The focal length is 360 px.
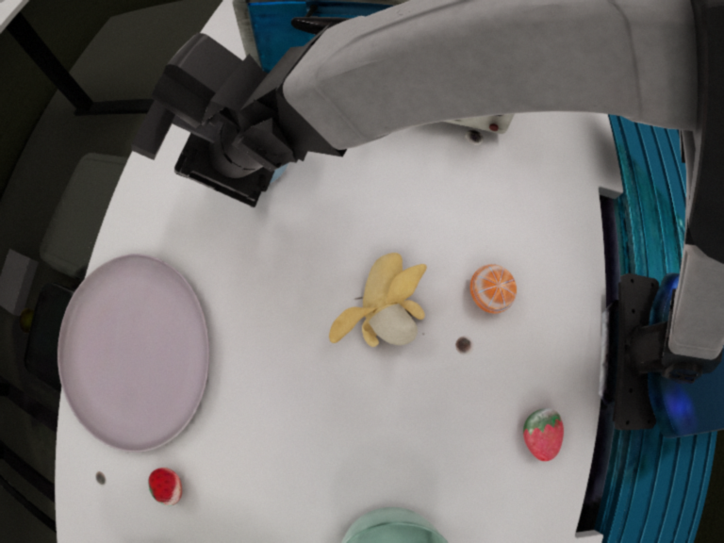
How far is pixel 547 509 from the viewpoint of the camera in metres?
0.347

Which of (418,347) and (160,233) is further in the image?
(160,233)

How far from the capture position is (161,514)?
0.350m

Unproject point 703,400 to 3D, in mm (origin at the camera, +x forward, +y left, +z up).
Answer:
(292, -435, -164)

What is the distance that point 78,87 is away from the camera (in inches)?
44.67

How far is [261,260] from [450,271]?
236 millimetres

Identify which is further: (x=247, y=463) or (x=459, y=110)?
(x=247, y=463)

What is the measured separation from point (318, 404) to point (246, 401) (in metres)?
0.087

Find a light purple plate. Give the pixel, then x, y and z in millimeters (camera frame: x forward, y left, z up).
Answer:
(146, 381), at (398, 280, -143)

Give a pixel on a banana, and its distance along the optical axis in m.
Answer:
[390, 281], 0.385 m

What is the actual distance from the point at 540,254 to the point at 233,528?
53.2 centimetres

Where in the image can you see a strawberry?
[545,426]

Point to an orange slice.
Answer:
(498, 298)

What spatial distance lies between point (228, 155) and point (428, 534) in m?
0.456

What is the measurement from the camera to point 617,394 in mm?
351

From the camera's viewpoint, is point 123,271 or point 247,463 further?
point 123,271

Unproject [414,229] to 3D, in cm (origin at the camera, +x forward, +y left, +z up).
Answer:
(45.2, -6.6, 5.3)

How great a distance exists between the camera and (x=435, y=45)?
0.116 meters

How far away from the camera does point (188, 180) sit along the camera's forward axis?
0.481 metres

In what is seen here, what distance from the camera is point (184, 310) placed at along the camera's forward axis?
1.393 ft

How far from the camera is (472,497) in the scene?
0.359m
